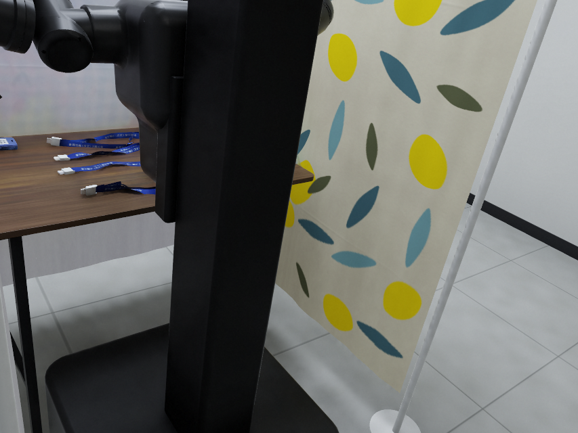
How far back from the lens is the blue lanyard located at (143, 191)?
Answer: Estimated at 1.4 metres.
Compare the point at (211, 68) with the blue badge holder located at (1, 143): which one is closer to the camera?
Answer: The nearer one is the point at (211, 68).
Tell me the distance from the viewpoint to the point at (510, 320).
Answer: 2.4 metres, roughly.
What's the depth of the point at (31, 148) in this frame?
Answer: About 1.5 metres.
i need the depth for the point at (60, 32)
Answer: That's 0.8 metres.
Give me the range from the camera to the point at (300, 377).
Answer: Depth: 1.8 metres.
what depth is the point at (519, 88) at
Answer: Approximately 1.1 metres.
